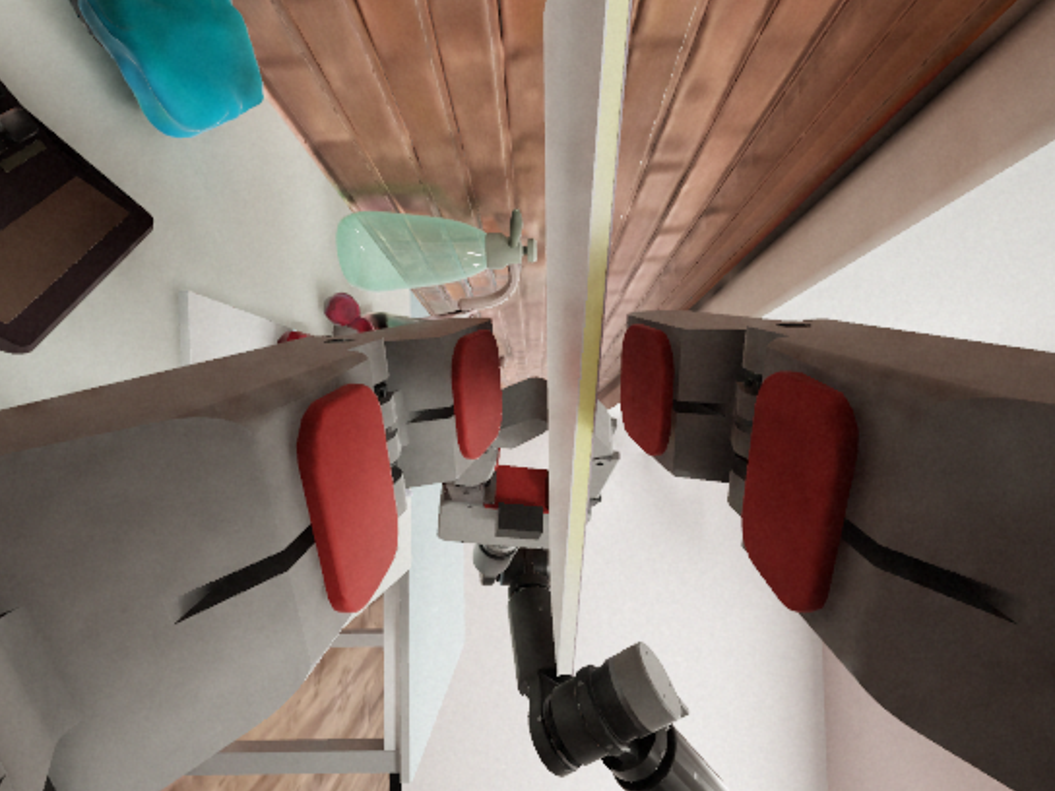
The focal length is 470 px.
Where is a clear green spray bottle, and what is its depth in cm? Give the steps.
Position in the image: (377, 264)
Edge pixels: (337, 252), (484, 252)
Span in the image = 484 - 337 = 147 px
True span ≈ 19.9 cm
Distance = focal length × true span / span in the image = 470 × 19.9 / 147 = 63.6 cm
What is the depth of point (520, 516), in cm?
41.7
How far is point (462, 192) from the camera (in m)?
0.68
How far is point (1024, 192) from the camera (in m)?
0.46
